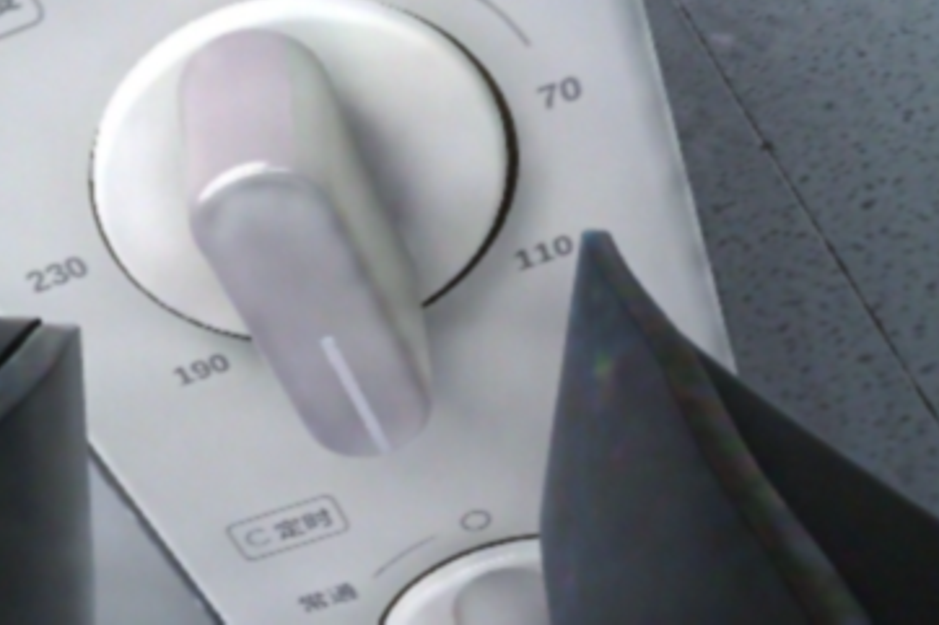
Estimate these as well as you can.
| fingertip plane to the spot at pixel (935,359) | 150 millimetres |
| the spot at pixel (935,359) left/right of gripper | right |
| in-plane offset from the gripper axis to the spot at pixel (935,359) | right 121 millimetres; down 81 millimetres |
